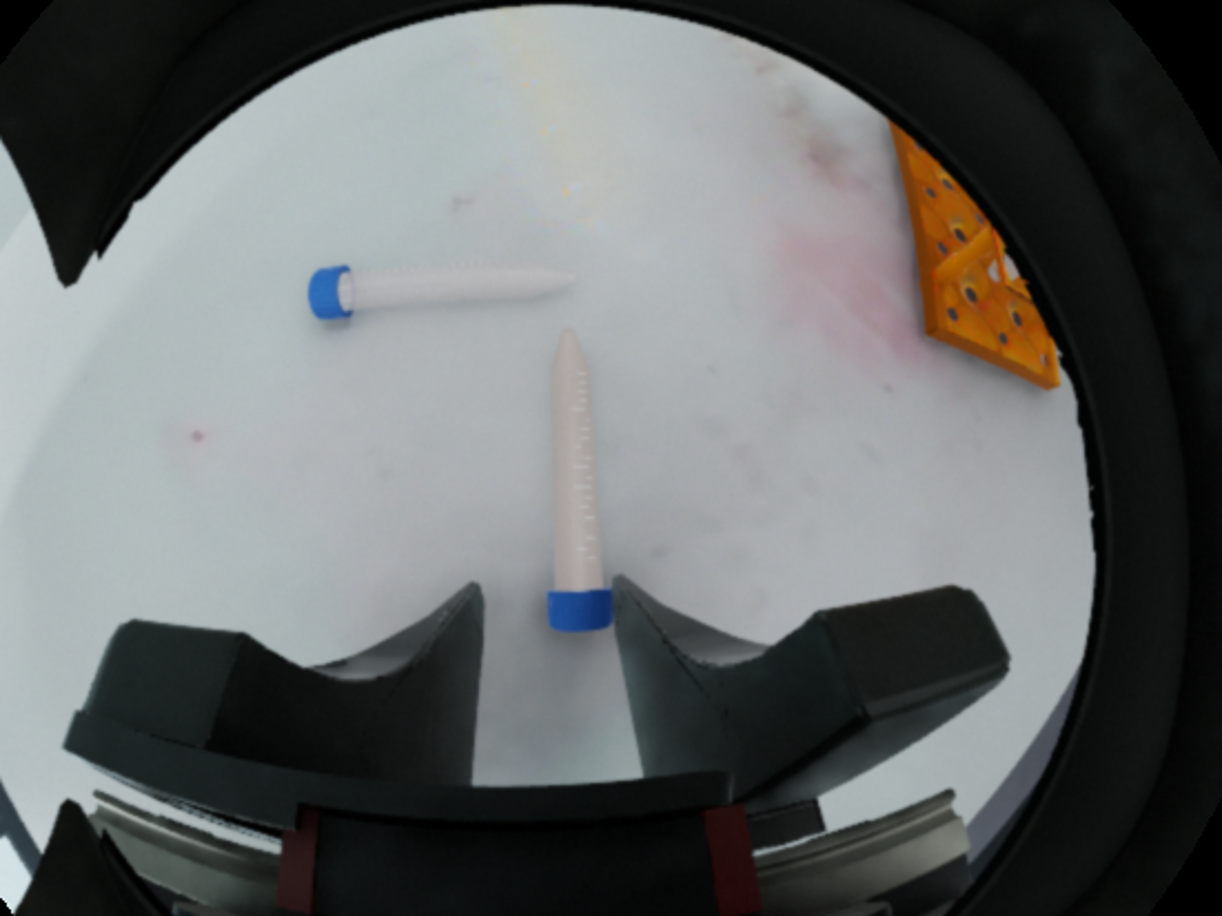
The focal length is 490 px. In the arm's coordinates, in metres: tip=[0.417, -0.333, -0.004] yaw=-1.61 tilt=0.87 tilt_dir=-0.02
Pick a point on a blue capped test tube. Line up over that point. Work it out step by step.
Blue capped test tube: at (566, 442)
Spot straight below the gripper: (548, 569)
Gap right in the picture ~ 0.008 m
Gap up in the picture ~ 0.041 m
Picture right, in the arm's axes = (cos(yaw), sin(yaw)) = (cos(-1.61), sin(-1.61)) = (-0.039, -0.999)
Picture up, in the arm's axes = (-sin(yaw), cos(yaw)) = (0.999, -0.039)
Move = gap right * picture right + gap up * picture up = 0.008 * (-0.039, -0.999) + 0.041 * (0.999, -0.039) = (0.041, -0.010) m
New position = tip + move = (0.417, -0.333) + (0.041, -0.010) = (0.458, -0.343) m
Distance to move = sqrt(0.041**2 + (-0.010)**2) = 0.042 m
Lined up before the move (within 0.02 m)? 0.042 >= 0.02, so no
